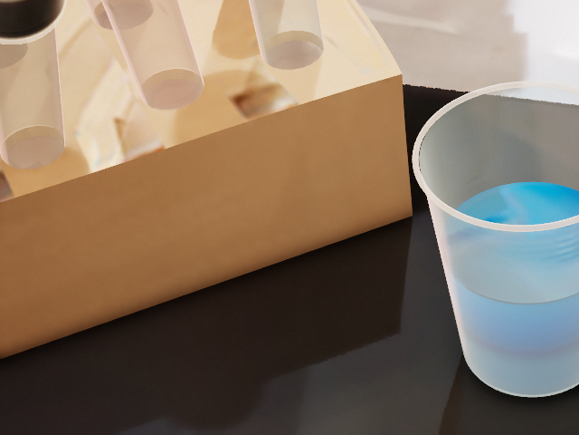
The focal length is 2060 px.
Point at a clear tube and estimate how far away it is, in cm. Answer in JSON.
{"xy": [137, 33], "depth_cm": 64.5}
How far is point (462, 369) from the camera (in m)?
0.69
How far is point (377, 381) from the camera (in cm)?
68.8
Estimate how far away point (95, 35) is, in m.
0.72
